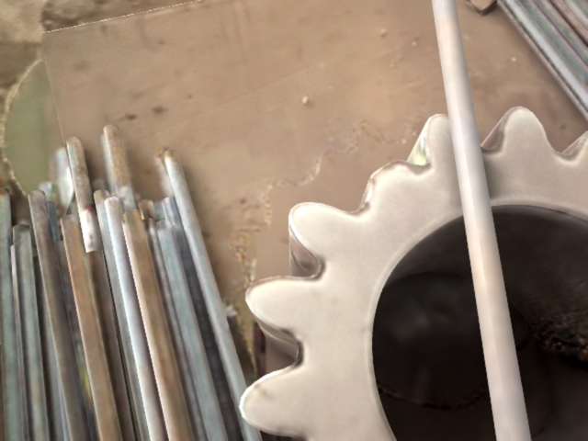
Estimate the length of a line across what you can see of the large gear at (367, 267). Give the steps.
True size ≈ 15.6 cm
Edge pixels: (288, 436), (440, 113)
Size in the image = √((440 - 288)² + (436 - 113)²) = 357 px
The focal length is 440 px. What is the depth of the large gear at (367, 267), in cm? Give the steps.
Depth = focal length × true size / size in the image = 440 × 15.6 / 357 = 19.2 cm
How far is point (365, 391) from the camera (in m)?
0.167
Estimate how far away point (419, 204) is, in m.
0.195
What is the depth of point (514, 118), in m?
0.211
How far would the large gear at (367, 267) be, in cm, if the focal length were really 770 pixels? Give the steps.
Depth = focal length × true size / size in the image = 770 × 15.6 / 357 = 33.6 cm
